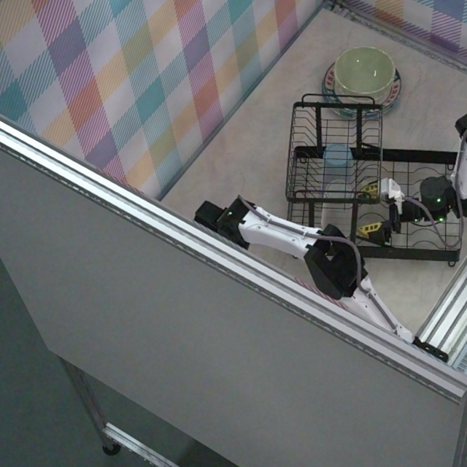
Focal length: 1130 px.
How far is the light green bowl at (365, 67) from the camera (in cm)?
290.8
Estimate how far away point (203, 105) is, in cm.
275.2
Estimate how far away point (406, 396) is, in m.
1.639
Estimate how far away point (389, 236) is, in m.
2.574
